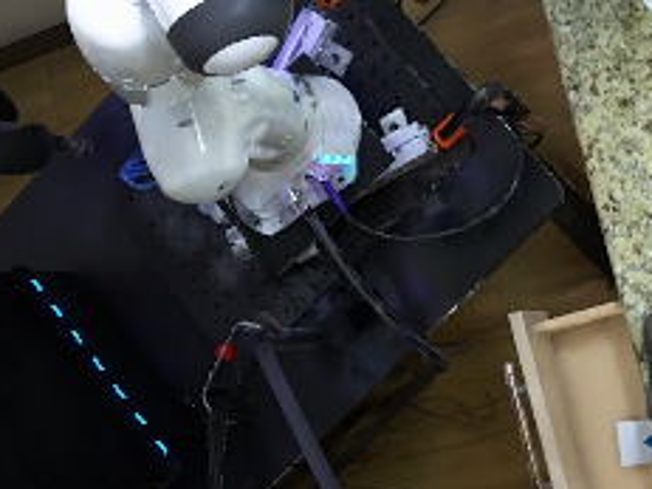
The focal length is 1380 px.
Let me know the depth of point (390, 337).
(A) 0.73 meters
(B) 1.83 meters
(C) 1.15 meters
Answer: B
For this image, is the camera closer to the drawer at (571, 349) or not, when compared with point (433, 408)?
(A) Yes
(B) No
Answer: A
Find the depth of the laptop at (66, 419).
(A) 0.27 meters
(B) 0.94 meters
(C) 0.50 meters
(D) 1.76 meters
Answer: D
What depth does the camera see point (156, 315) at?
(A) 1.98 meters
(B) 4.25 meters
Answer: A
How far back from the lens is point (548, 4)?
(A) 0.40 meters
(B) 1.64 meters
(C) 3.30 meters
(D) 0.81 meters
Answer: B
how far away is the drawer at (571, 349) from the laptop at (66, 419)
(A) 1.02 meters
(B) 0.64 meters
Answer: B
If I'm looking through this camera, how far away is point (280, 337)?
(A) 1.12 meters
(B) 1.75 meters
Answer: B
